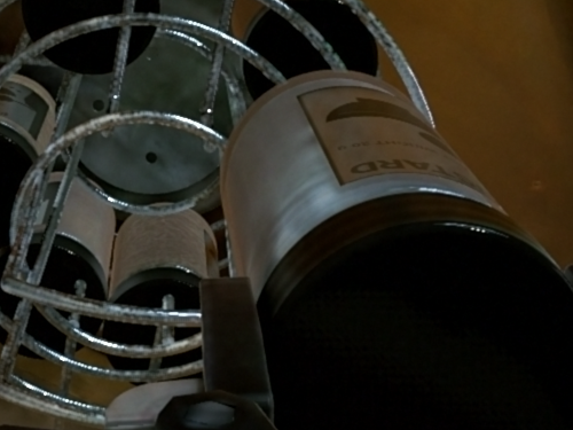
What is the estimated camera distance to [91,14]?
1.256 ft

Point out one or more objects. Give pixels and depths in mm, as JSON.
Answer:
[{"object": "wire spice rack", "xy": [132, 139], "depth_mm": 496}]

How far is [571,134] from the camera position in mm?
524

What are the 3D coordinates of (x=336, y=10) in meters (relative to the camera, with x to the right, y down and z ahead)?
(0.016, -0.066, 0.390)

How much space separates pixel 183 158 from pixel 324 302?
1.161ft

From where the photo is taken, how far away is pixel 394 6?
0.499m

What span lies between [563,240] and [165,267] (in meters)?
0.201

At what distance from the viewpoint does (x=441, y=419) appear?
15.9 centimetres

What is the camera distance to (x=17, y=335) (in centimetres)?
29.0

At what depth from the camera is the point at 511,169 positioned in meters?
0.527

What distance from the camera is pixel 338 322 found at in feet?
0.500

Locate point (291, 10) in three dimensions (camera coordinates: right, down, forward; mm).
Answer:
(1, -60, 354)

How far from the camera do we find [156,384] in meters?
0.139

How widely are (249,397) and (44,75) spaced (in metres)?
0.374
